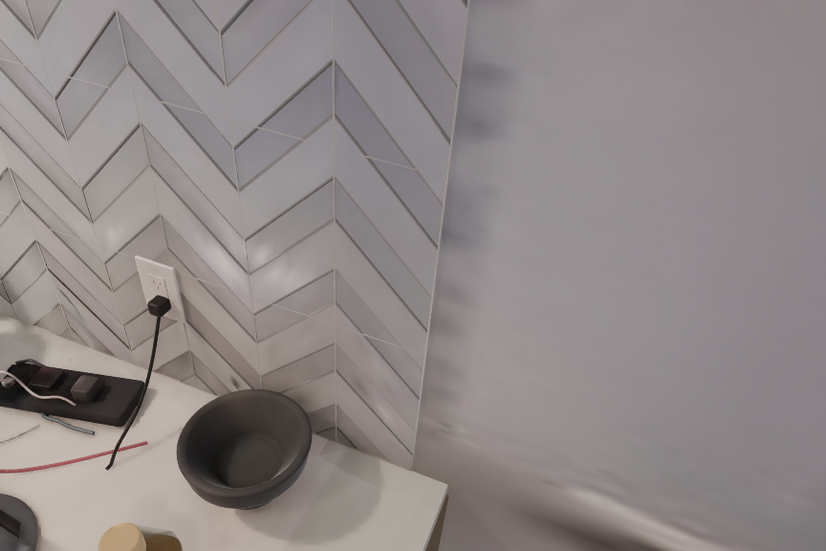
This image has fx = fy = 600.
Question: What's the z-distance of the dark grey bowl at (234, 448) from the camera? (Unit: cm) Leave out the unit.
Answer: 102.2

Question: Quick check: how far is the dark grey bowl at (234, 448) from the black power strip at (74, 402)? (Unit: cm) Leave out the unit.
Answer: 32.4

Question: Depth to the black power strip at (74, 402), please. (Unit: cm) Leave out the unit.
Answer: 108.7

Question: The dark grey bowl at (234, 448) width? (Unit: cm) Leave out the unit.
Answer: 20.4

